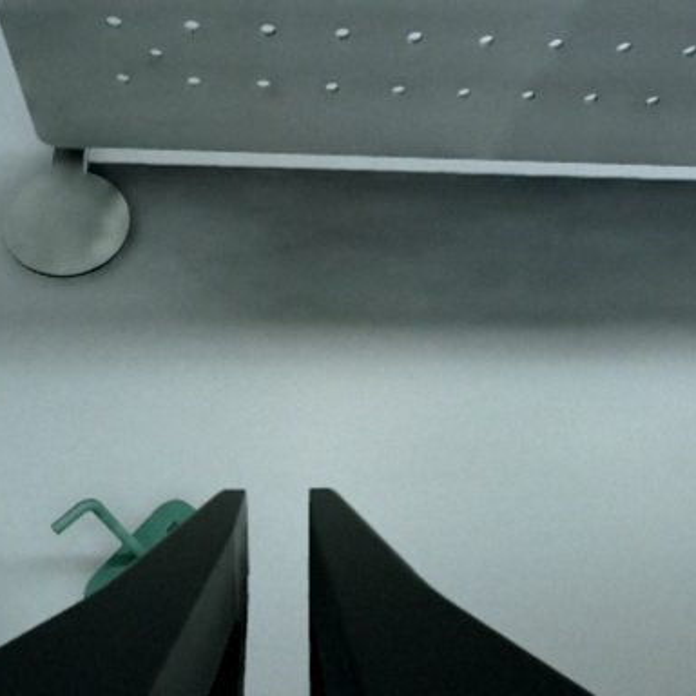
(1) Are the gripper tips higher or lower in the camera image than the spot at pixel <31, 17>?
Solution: The gripper tips are lower in the camera image.
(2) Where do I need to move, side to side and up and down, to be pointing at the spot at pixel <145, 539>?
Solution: Jog 1.9 in to the left and 4.1 in down.
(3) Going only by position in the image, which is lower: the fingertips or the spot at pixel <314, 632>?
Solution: The spot at pixel <314, 632> is lower in the image.
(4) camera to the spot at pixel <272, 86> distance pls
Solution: It's about 11.0 in away.
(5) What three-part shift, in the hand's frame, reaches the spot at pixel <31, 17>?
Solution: 3.4 in to the left, 2.3 in up and 7.8 in forward.
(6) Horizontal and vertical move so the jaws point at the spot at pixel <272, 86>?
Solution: 0.3 in to the left and 1.4 in up should do it.
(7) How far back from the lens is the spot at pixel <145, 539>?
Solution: The spot at pixel <145, 539> sits about 9.9 in away.
